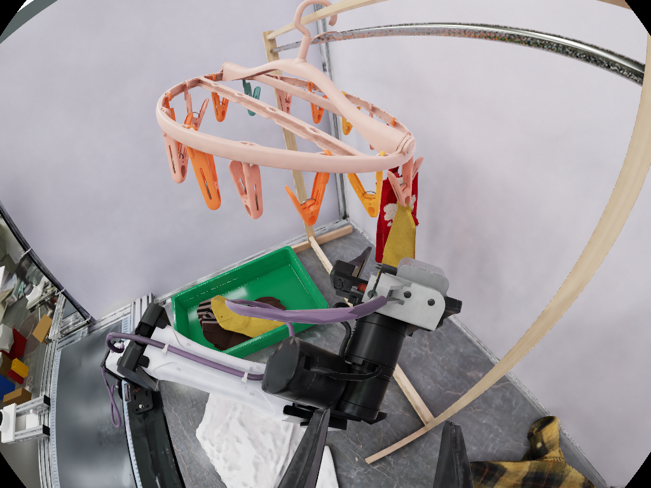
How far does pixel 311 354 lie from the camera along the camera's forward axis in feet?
0.690

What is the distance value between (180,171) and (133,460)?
653 millimetres

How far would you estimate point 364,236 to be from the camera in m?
0.858

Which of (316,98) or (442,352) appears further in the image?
(442,352)

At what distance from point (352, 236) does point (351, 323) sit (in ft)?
1.009

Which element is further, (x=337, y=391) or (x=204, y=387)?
(x=204, y=387)

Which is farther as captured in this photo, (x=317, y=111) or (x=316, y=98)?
(x=317, y=111)

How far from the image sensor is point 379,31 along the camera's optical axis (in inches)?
6.32

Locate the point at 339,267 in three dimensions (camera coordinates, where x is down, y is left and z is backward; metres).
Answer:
(0.023, -0.013, -0.259)

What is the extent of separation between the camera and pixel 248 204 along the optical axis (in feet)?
0.772

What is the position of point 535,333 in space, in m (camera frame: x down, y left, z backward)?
(0.057, -0.132, -0.124)

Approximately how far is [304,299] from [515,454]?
24.29 inches

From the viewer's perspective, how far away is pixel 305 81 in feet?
1.385

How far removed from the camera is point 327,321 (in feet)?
0.431

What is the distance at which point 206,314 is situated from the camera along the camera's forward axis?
0.636 metres

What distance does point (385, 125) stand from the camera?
24.8cm

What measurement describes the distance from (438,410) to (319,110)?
0.630m
